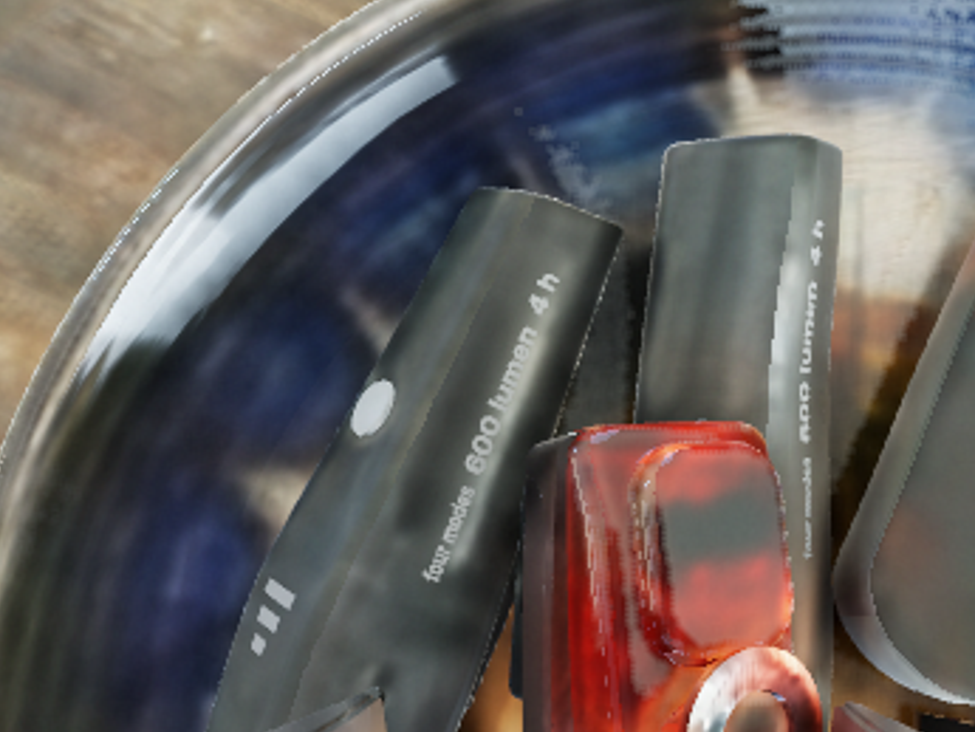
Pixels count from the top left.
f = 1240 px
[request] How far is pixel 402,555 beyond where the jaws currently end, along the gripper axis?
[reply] around 1.0 inches
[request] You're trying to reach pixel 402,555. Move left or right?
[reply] left
